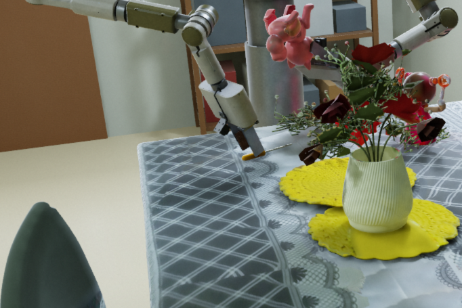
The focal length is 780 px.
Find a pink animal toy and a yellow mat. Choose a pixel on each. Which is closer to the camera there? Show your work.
Pink animal toy: at (299, 52), depth ≈ 181.2 cm
Yellow mat: at (417, 232), depth ≈ 137.7 cm
Comparison: 137.7 < 181.2
Answer: yellow mat
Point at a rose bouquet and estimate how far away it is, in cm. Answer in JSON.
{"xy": [358, 120], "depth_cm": 136.2}
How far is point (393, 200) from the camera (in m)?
1.357
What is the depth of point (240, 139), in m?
1.812
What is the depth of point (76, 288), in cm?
127.9
